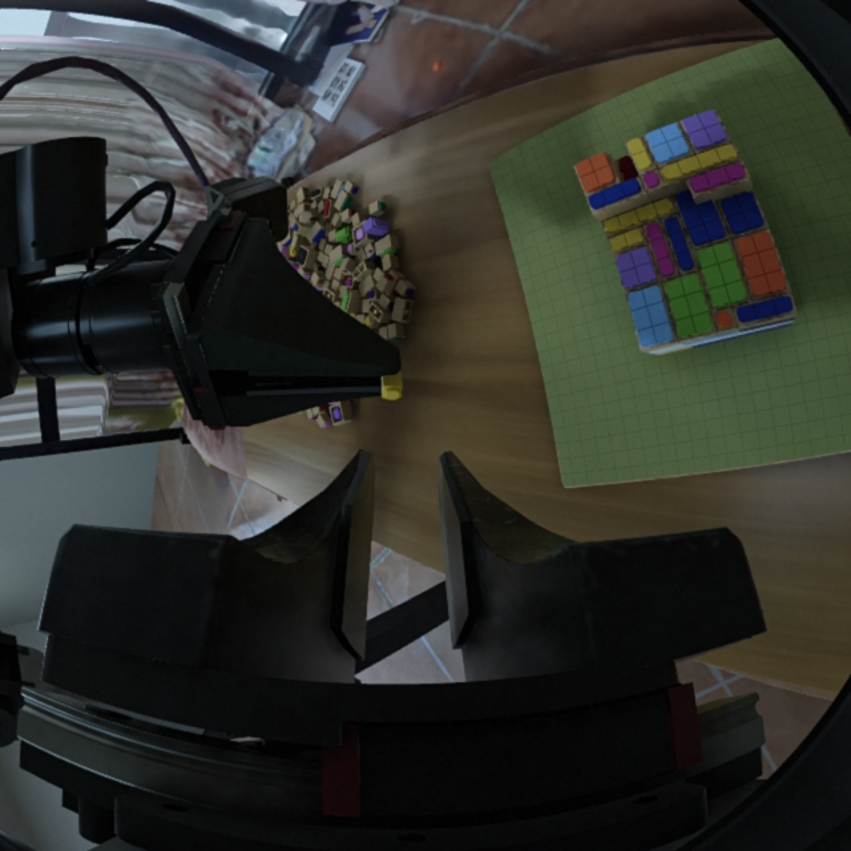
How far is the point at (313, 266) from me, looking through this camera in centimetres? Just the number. 34.9
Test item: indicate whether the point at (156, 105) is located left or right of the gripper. left
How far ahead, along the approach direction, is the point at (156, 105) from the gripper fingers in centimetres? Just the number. 18.9
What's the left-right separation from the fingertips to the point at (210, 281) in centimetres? left by 8.3
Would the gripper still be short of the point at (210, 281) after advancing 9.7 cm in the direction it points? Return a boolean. false
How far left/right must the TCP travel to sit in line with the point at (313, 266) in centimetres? left by 8.1
